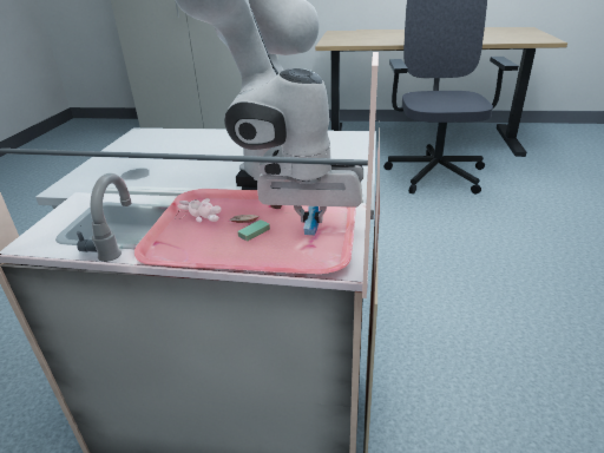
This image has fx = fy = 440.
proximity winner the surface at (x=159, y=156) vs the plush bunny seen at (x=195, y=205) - The surface at (x=159, y=156).
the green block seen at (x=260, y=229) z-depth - 897 mm.
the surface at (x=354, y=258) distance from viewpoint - 829 mm.
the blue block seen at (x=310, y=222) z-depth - 883 mm.
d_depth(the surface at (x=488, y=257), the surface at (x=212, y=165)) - 787 mm.
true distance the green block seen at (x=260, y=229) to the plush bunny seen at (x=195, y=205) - 164 mm.
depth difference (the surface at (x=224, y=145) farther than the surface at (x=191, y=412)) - 372 mm.
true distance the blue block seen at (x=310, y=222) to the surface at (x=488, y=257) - 1466 mm.
